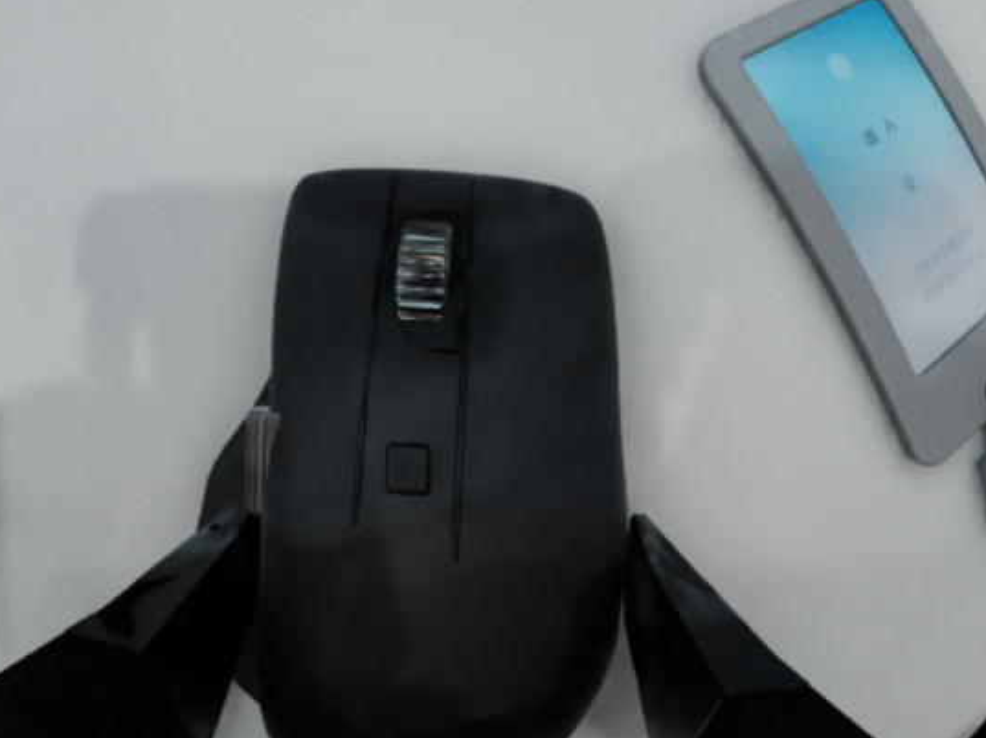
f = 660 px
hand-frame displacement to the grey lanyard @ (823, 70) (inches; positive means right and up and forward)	(3, 3, 3)
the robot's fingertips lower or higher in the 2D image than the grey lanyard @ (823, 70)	lower
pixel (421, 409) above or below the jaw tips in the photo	above
